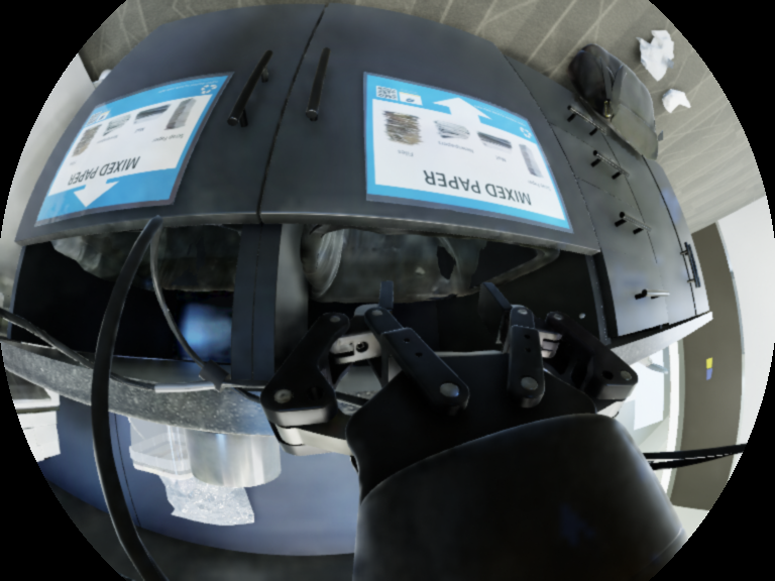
(1) Give the end-effector-frame move to pixel (487, 201), all three parts.
Solution: 8.0 centimetres right, 4.8 centimetres up and 13.9 centimetres forward to get there.
(2) What planar move lines the claw up with pixel (464, 226), no forward motion?
Solution: 4.6 centimetres right and 2.4 centimetres up to line up with pixel (464, 226).
(3) To grab the drawer located at (635, 291), do I steer left or right?
Solution: The answer is right.
